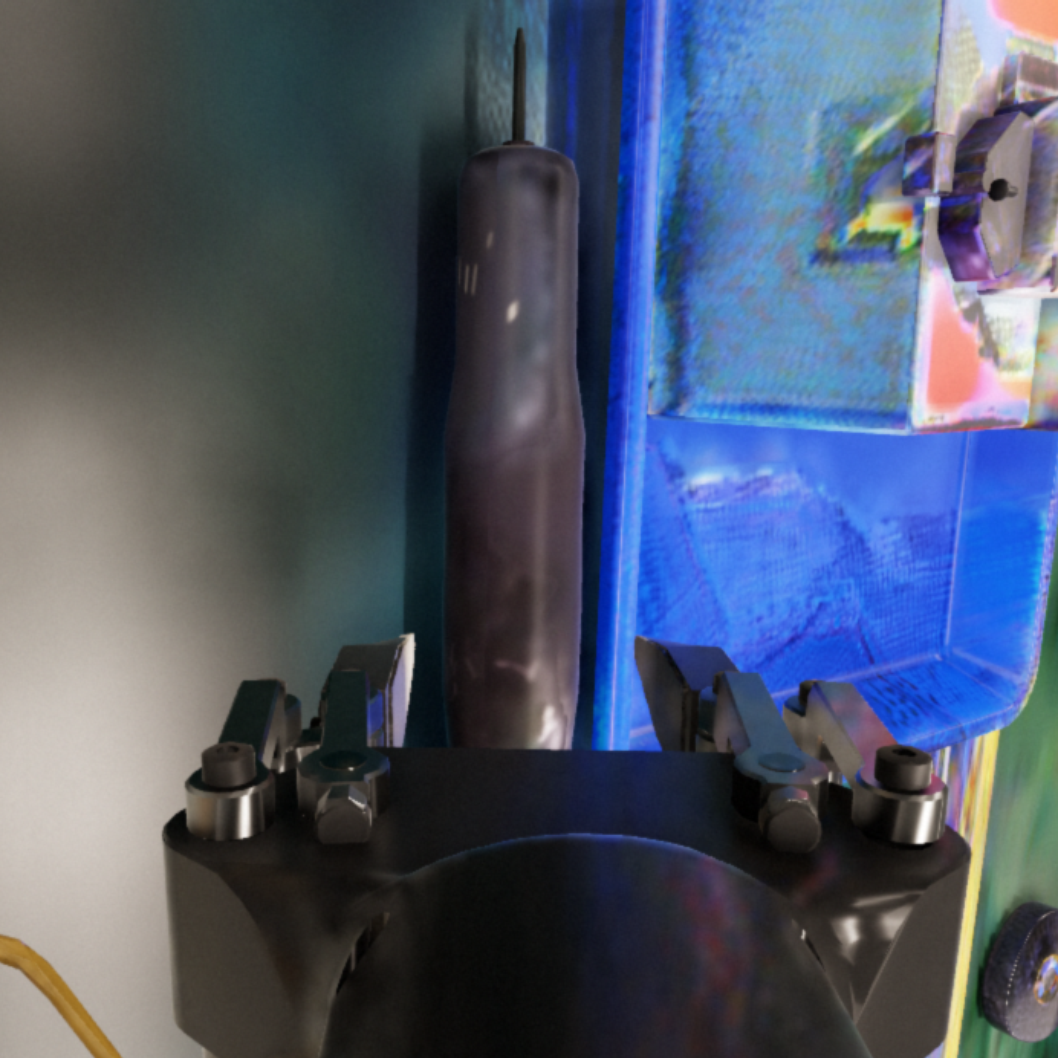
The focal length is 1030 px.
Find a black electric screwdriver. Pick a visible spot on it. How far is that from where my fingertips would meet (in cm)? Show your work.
Where the fingertips would meet: at (524, 645), depth ≈ 23.4 cm
Black electric screwdriver: at (508, 269), depth ≈ 24.7 cm
Forward = object depth - fingertip depth = 24.7 - 23.4 = 1.3 cm
Right of the fingertips ≈ -0.3 cm
Down from the fingertips ≈ -8.9 cm
Straight-line distance = √(forward² + right² + down²) = √(1.3² + (-0.3)² + (-8.9)²) = 9.0 cm
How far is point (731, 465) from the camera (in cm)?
34.5
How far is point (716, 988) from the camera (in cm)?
7.1
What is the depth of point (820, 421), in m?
0.268
